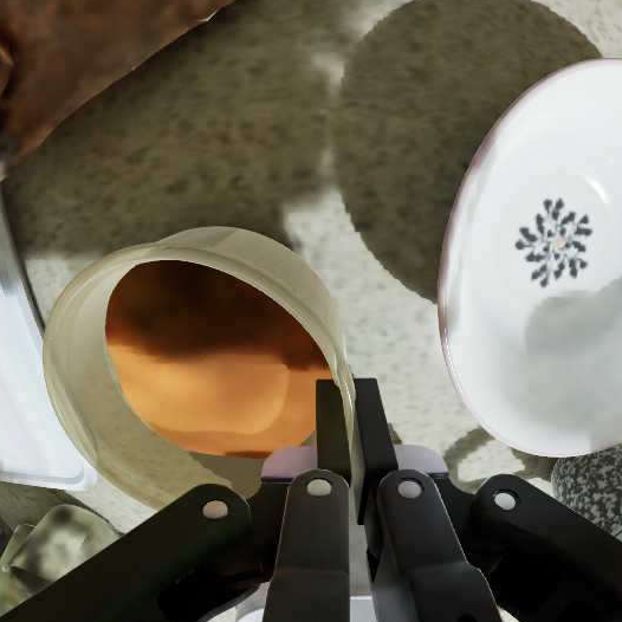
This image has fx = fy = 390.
the white bowl located at (557,272) offset from the jaw tips along pointing direction: 0.058 m
the white bowl located at (557,272) L/R of the jaws: Right
vertical aim offset for the white bowl located at (557,272), gripper frame: 0.029 m up
